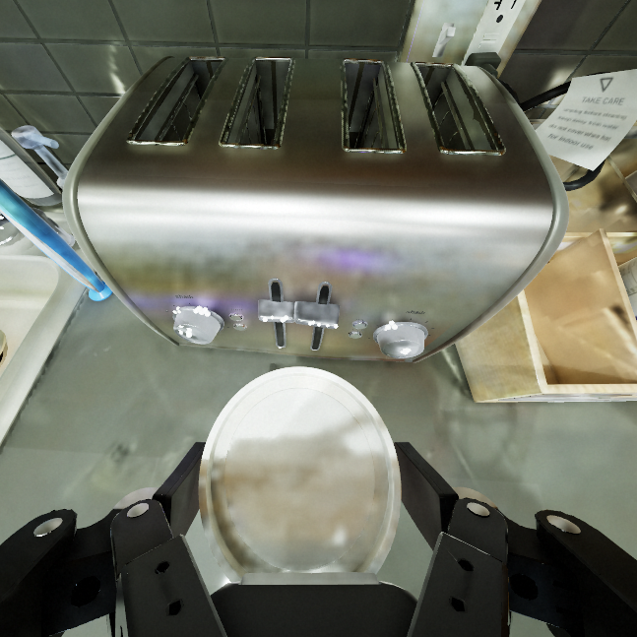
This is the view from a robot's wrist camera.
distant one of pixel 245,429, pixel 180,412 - pixel 180,412
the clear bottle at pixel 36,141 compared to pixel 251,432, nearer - pixel 251,432
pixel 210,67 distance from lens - 189 mm
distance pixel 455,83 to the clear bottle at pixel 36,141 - 344 mm
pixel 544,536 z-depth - 76 mm
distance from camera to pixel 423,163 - 137 mm
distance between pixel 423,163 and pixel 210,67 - 214 mm
